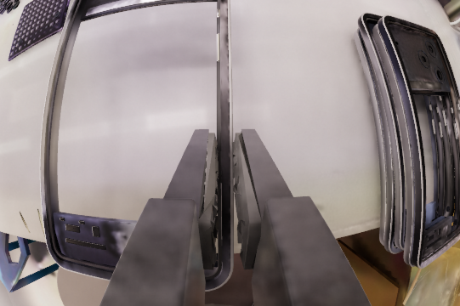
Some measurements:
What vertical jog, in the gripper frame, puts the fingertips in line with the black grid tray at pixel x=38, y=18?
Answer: It's 3.7 in up.
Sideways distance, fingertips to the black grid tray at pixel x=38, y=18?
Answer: Looks like 7.3 in to the left.
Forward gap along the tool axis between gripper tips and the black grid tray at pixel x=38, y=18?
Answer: 4.6 in ahead.
